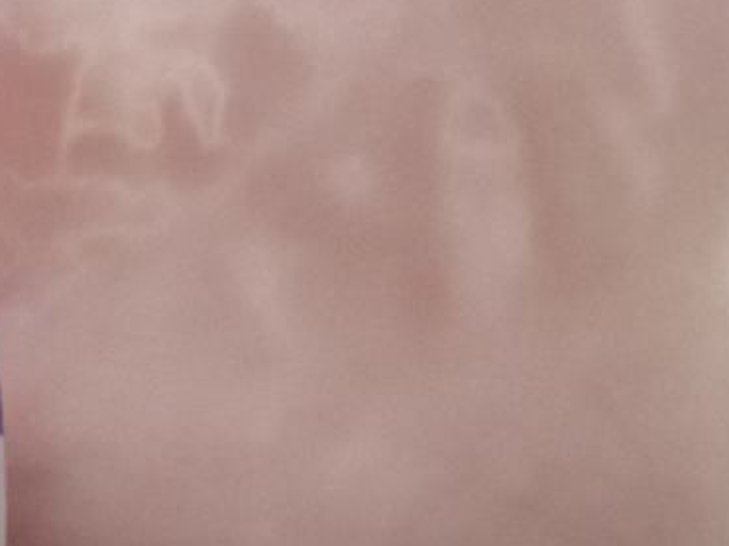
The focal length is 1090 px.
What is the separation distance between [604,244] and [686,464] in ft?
0.050

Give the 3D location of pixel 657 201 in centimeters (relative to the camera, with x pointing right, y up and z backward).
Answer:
(1.9, 0.5, -7.1)

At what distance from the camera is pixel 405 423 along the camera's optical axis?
76 mm

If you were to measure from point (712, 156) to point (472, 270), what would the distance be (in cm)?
1.7

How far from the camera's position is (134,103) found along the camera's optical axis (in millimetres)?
73

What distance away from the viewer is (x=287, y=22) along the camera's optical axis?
0.233 ft

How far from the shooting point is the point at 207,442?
0.080 metres

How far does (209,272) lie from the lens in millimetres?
76

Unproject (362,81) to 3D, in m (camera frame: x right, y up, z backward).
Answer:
(0.000, 0.012, -0.071)

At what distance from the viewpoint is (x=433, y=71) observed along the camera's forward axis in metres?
0.071

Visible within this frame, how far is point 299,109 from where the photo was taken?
7.2 centimetres

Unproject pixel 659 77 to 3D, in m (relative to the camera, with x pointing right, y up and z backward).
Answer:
(0.018, 0.012, -0.070)

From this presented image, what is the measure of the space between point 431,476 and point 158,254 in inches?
0.97

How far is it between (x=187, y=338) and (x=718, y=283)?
0.119 feet

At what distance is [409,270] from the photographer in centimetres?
7.4

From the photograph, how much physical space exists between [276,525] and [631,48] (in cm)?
4.2

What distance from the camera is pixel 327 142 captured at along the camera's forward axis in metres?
0.072
